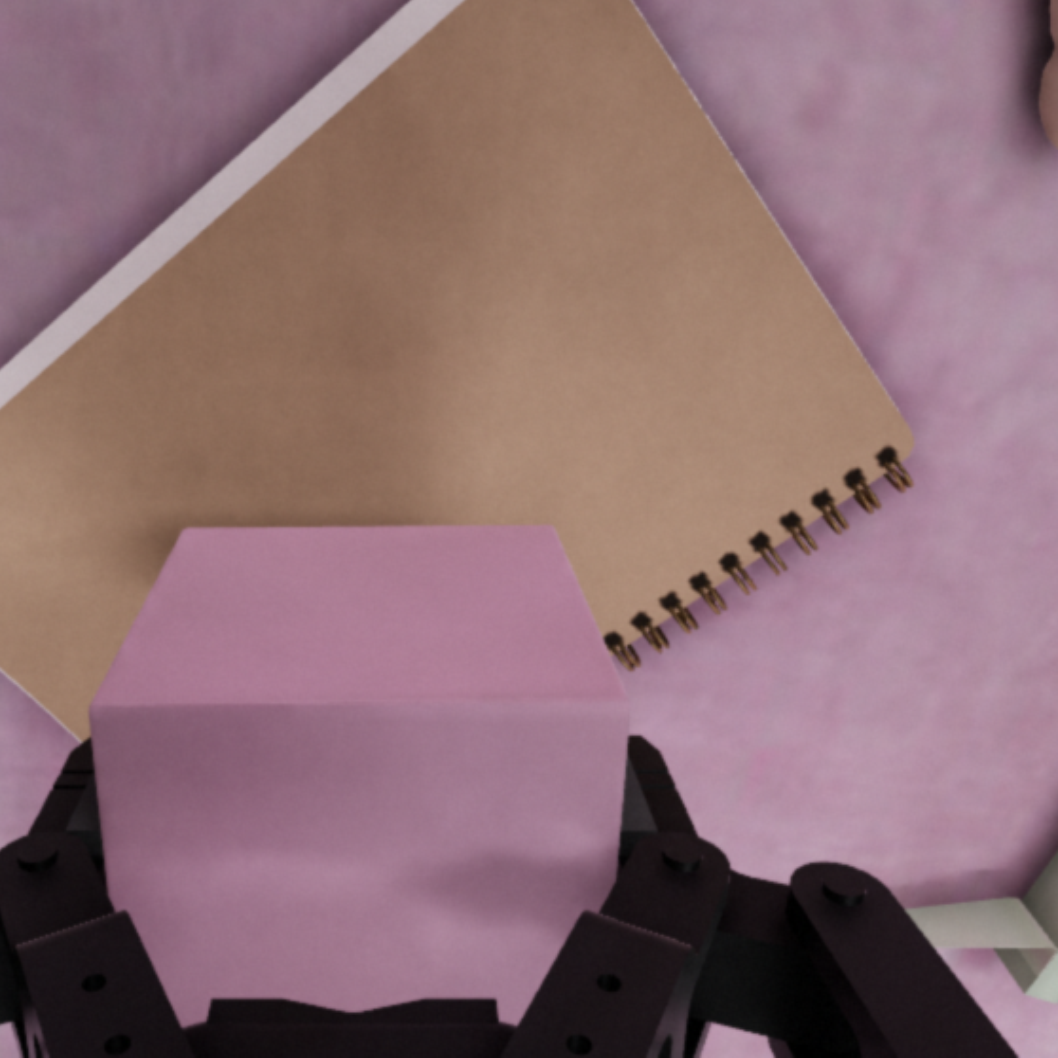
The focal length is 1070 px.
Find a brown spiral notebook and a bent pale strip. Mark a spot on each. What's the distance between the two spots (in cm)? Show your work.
Brown spiral notebook: pixel (531, 209), depth ≈ 22.8 cm
Bent pale strip: pixel (948, 930), depth ≈ 29.1 cm
Offset across the image ≈ 21.6 cm
Depth offset = 29.1 - 22.8 = 6.3 cm
Total distance = sqrt(offset across the image^2 + depth offset^2) = sqrt(21.6^2 + 6.3^2) = 22.5 cm
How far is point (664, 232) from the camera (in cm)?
22.9
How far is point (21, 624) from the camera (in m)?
0.262
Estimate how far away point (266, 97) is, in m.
0.231
